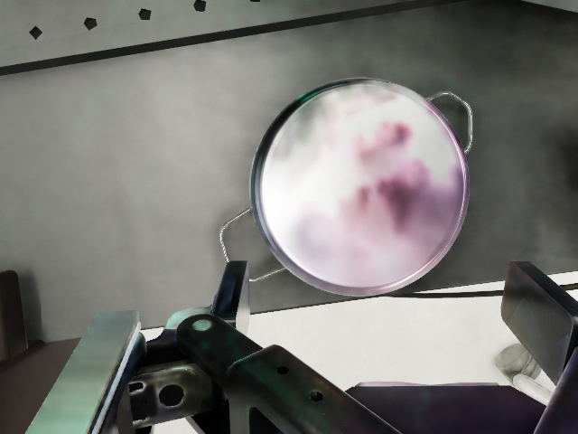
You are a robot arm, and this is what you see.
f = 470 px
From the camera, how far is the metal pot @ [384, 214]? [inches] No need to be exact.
7 inches.
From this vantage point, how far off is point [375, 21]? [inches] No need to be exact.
9 inches.
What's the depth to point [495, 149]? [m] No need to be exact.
0.23 metres.
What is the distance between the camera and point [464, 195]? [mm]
178 millimetres.
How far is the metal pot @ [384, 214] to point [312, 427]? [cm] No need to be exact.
11 centimetres.
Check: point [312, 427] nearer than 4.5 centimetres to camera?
No.
